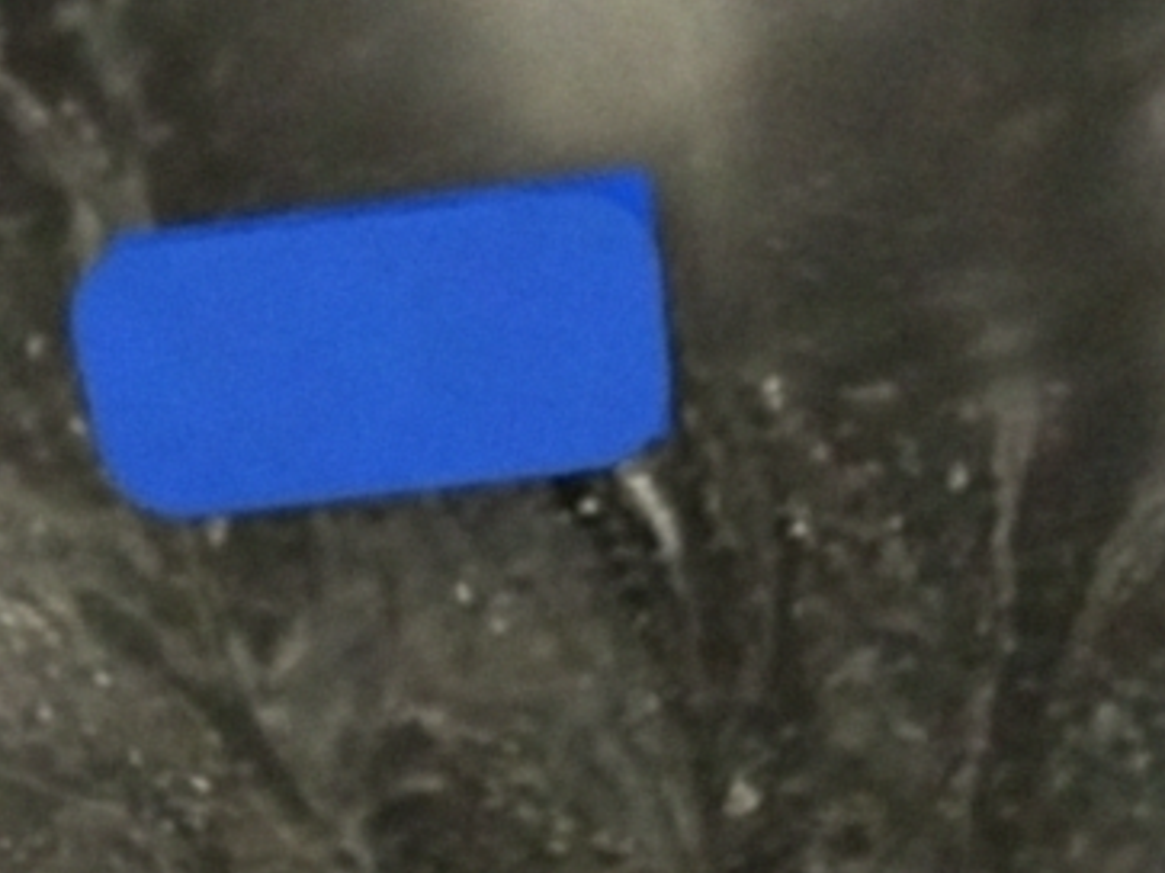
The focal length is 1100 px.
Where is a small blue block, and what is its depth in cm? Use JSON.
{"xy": [190, 425], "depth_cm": 11.3}
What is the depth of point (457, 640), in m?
0.182
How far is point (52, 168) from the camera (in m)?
0.161
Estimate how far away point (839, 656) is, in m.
0.183
